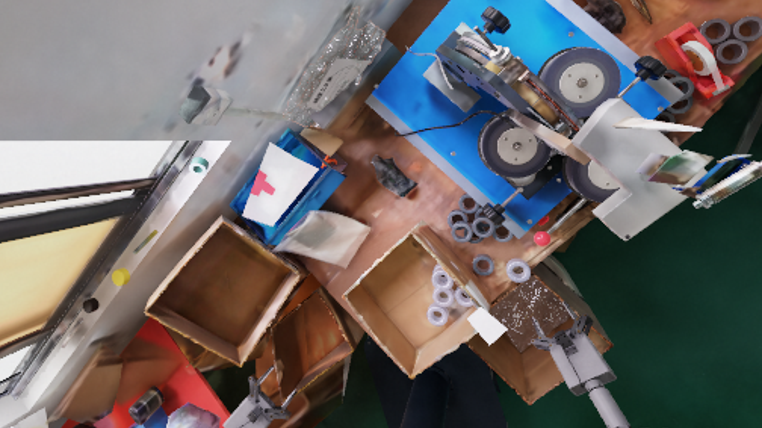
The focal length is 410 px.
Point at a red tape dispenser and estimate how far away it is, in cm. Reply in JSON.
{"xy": [691, 64], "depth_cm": 99.9}
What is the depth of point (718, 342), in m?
1.652
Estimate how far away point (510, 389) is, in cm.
195.2
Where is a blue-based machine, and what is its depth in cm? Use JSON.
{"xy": [436, 70], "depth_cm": 98.2}
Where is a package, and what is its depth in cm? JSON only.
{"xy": [346, 58], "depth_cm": 110.8}
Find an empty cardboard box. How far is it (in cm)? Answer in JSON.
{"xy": [212, 301], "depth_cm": 131.5}
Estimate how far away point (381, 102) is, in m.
1.092
